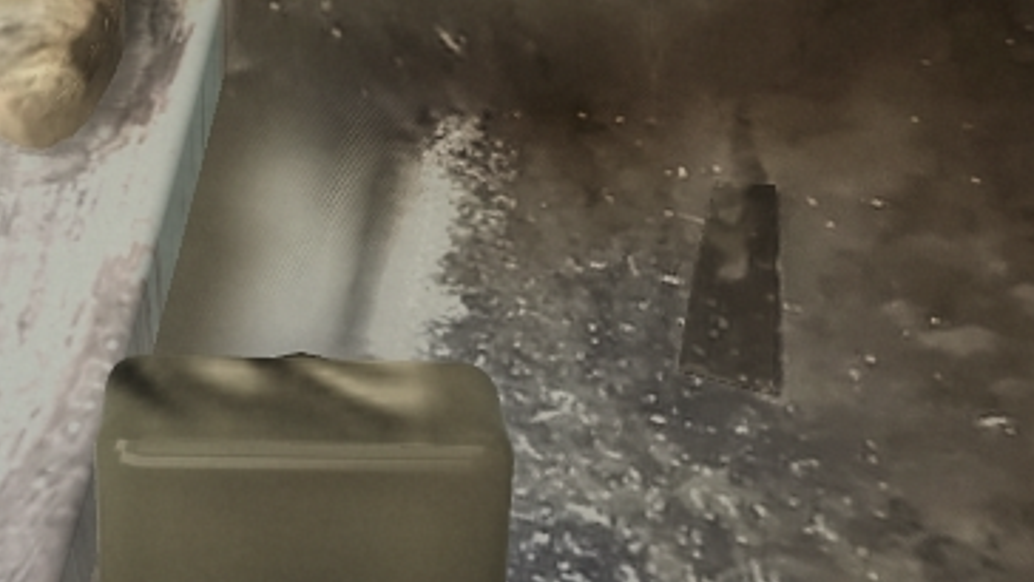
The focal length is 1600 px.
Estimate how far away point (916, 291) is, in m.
0.382
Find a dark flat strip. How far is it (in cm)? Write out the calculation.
Location: (742, 222)
Opposite edges: (690, 284), (775, 288)
Size in the image = √((775 − 690)² + (288 − 284)²) = 85 px
True size ≈ 2.0 cm
Depth = focal length × true size ÷ size in the image = 1600 × 2.0 ÷ 85 = 37.6 cm
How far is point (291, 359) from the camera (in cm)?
9.4
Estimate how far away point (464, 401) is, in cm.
9.0
